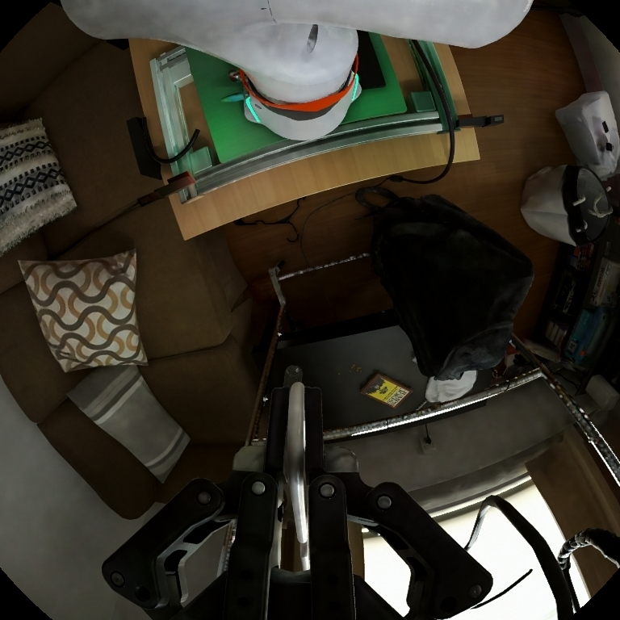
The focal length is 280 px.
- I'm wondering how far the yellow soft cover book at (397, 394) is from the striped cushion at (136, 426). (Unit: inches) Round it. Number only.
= 43
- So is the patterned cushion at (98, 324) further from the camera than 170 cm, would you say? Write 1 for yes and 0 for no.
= 0
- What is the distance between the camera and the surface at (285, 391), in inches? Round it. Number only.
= 4
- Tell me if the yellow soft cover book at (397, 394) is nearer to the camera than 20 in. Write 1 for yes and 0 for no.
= 0
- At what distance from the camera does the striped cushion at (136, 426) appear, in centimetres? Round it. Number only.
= 95
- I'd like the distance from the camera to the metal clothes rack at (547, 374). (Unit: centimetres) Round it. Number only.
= 45
